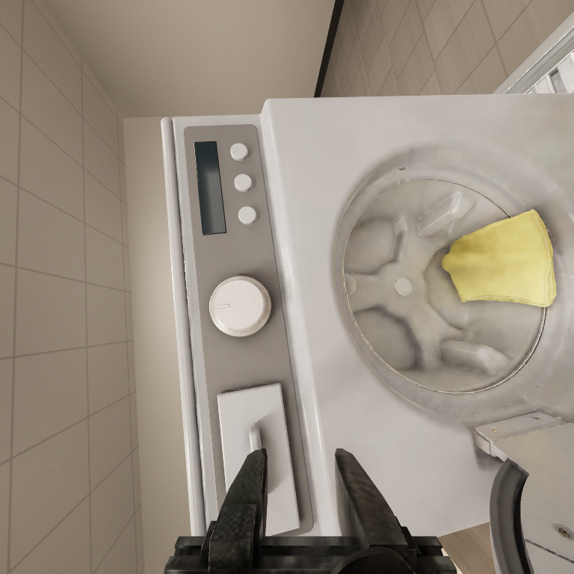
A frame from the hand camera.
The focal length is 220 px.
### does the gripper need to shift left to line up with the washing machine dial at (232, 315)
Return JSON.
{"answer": true}

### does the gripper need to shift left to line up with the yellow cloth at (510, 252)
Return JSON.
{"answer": false}

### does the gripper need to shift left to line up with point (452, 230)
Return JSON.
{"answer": false}

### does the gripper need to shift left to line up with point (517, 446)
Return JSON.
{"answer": false}

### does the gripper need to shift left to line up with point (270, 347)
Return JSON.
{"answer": true}

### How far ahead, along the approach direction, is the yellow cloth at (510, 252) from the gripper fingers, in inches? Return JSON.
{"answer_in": 5}

